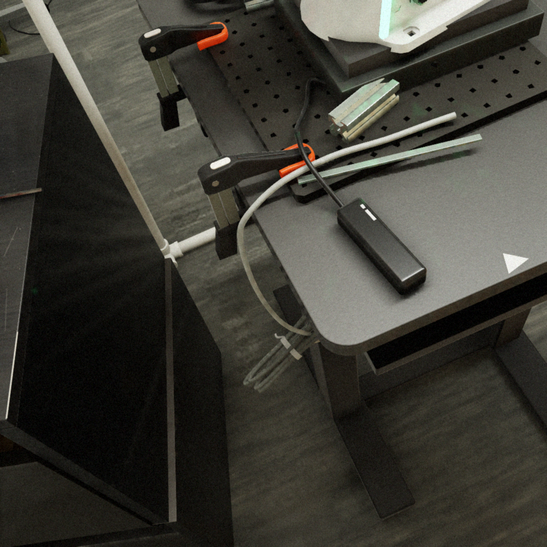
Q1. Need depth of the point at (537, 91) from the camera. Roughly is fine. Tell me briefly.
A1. It's roughly 62 cm from the lens.

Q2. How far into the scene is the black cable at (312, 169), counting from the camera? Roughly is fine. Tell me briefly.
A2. Looks like 59 cm.

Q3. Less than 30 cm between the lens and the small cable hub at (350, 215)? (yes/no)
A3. No.

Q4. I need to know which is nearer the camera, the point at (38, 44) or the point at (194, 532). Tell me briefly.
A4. That's the point at (194, 532).

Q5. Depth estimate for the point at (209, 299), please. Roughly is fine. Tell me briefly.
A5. Estimated at 170 cm.

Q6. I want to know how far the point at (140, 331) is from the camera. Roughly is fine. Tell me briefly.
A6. Its depth is about 98 cm.

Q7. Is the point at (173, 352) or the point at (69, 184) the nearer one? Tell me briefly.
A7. The point at (69, 184) sits closer.

